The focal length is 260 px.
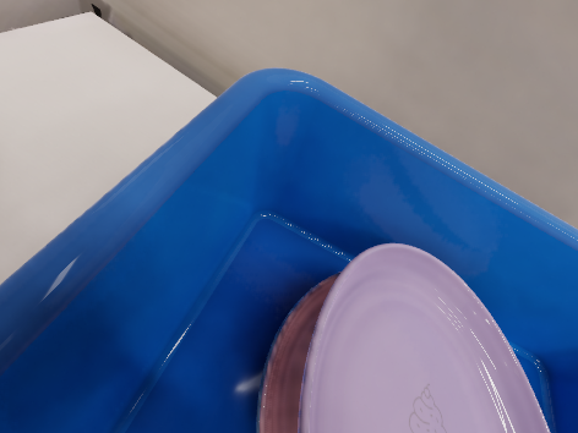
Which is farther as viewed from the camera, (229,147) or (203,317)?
(203,317)

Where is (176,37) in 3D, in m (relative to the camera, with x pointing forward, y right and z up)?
(0.343, -0.140, 0.223)

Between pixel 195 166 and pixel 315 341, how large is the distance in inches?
3.44

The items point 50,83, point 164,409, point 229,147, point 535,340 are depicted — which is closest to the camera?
point 229,147

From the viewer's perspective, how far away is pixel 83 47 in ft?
0.997

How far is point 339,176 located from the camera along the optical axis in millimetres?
200

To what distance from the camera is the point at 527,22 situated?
0.581ft

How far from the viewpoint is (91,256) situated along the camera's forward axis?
8.3cm

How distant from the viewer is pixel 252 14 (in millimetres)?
273

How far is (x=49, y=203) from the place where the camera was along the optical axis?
0.686ft

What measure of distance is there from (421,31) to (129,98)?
0.930 ft

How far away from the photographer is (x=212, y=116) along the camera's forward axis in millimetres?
127

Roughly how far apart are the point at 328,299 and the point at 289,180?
0.129 metres

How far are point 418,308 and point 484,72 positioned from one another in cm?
19.0

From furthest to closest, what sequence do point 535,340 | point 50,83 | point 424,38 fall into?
point 50,83 > point 535,340 > point 424,38

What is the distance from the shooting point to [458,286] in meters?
0.188

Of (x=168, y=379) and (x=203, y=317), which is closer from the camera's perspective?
(x=168, y=379)

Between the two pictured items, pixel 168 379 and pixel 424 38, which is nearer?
pixel 168 379

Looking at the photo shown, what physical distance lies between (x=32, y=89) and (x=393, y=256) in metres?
0.351

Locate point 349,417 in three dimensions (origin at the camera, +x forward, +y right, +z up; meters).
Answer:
(0.113, 0.027, -0.091)

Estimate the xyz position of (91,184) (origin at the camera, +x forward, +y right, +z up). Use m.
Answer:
(0.226, -0.166, 0.026)

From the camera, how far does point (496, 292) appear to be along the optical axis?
0.217 meters

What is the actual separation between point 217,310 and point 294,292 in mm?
64
